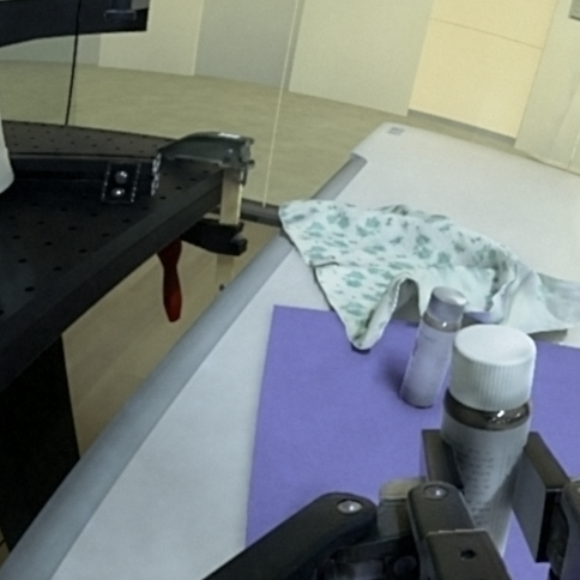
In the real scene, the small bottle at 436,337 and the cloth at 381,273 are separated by 19.8 cm, point to point.
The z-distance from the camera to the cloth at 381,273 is 52.8 cm.
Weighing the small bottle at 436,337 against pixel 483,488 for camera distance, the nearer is pixel 483,488.
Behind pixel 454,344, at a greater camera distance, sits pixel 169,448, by 17.1 cm.
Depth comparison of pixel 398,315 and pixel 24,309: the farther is pixel 398,315.
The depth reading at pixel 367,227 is 59.6 cm.
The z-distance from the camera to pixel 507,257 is 50.1 cm.
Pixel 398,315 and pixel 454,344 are 33.3 cm apart.
